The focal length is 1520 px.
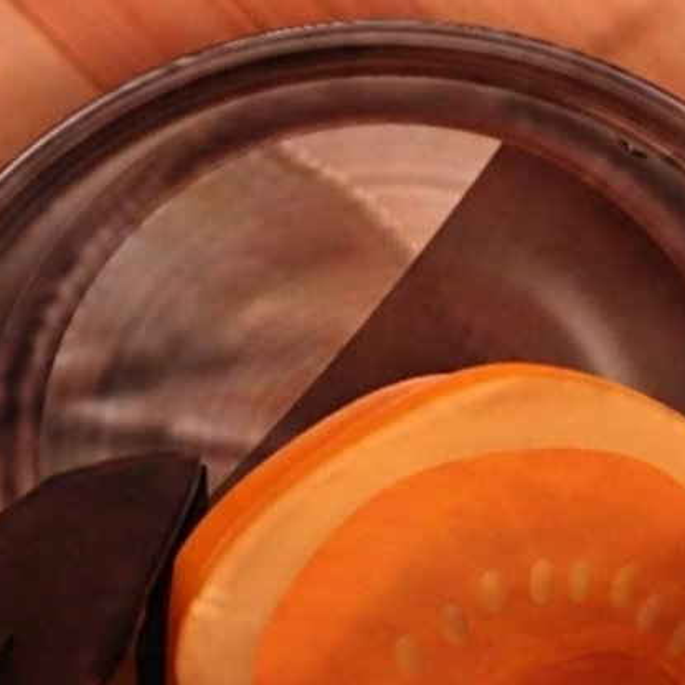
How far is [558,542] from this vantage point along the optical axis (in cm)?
10.1

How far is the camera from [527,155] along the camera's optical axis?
15.8 cm

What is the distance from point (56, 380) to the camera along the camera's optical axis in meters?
0.165

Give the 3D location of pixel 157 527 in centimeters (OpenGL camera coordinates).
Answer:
(-1.3, -1.3, -10.7)

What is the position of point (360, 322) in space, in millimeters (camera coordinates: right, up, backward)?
(2, 2, -163)

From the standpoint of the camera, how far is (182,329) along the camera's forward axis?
164 mm

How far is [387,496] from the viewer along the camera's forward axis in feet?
0.316

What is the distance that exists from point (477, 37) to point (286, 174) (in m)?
0.037

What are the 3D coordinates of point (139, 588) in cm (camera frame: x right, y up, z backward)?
(-1.3, -1.5, -9.7)

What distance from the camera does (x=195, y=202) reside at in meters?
0.160

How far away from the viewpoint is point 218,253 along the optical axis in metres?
0.161

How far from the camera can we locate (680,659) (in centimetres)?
10.7

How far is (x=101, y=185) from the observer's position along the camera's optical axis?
0.154 m
